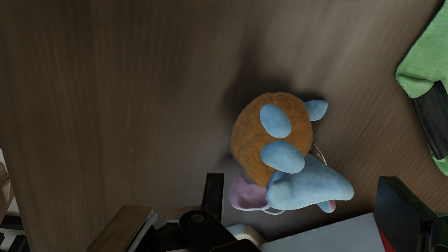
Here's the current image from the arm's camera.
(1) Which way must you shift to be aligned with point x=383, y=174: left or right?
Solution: Right
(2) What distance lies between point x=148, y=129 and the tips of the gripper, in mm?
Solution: 97 mm
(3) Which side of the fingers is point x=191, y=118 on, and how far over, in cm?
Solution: 5.2 cm to the left
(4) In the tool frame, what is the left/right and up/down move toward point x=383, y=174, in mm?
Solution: 70 mm to the right, then 24 mm down
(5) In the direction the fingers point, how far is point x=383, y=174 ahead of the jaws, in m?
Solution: 0.074 m
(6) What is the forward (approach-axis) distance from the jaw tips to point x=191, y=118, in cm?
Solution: 5.1 cm
